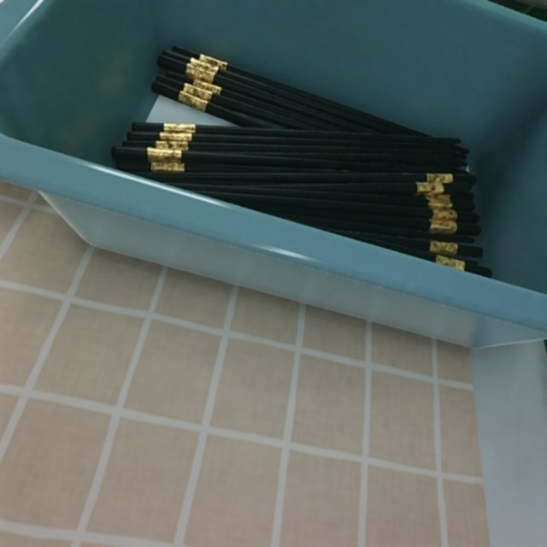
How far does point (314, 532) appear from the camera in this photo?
0.186 metres

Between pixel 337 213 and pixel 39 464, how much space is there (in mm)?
197

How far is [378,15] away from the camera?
0.894 ft

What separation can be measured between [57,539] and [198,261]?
0.124 meters

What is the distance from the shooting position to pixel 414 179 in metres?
0.280

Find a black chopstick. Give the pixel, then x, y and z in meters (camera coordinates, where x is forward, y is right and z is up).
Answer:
[452, 230], at (0.282, 0.116, 0.028)

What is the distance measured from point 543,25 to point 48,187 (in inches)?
11.96

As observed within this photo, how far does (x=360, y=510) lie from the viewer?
194 millimetres

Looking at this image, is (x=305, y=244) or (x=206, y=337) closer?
(x=305, y=244)

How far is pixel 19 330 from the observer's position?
0.652 feet

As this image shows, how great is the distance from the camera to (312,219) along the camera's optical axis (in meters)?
0.259

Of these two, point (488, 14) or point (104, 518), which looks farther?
point (488, 14)

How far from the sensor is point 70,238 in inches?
8.93

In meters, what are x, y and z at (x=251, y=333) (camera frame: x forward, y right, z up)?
(0.224, -0.011, -0.031)

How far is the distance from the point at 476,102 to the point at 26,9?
0.898 ft

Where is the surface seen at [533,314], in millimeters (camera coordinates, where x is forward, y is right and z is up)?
(155, 93, -14)

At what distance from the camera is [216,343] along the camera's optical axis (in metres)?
0.217

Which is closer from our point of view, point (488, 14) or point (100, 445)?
point (100, 445)
